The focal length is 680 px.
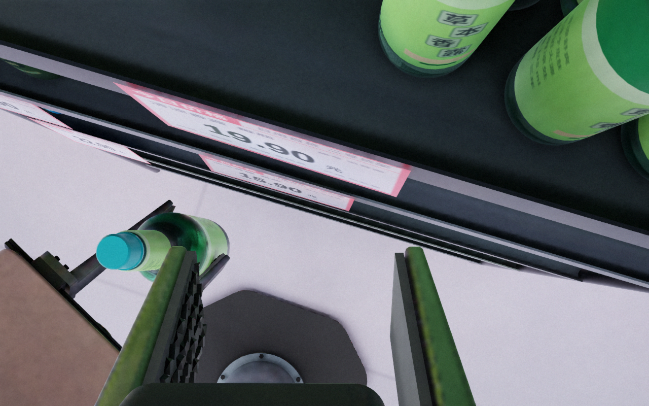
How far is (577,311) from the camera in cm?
158.5

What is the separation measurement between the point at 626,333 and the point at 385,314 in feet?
1.852

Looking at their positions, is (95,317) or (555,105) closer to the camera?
(555,105)

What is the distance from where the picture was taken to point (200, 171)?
1198 millimetres

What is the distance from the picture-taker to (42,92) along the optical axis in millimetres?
621

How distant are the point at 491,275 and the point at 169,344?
1.528 metres

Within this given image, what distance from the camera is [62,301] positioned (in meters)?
0.411

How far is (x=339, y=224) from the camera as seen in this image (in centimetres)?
159.5

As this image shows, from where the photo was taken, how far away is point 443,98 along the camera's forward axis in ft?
1.085

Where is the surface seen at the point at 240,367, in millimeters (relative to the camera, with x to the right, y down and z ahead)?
(-189, 368, 1512)

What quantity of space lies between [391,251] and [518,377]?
1.365 feet

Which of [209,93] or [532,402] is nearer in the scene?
[209,93]

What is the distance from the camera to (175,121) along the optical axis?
0.376m

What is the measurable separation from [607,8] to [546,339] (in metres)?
1.488

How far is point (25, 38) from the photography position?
332mm

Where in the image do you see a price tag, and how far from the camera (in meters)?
[341, 165], 0.349 meters

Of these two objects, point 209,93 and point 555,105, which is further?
point 209,93

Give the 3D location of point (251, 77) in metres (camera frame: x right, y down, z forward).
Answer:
(-0.036, -0.061, 0.331)
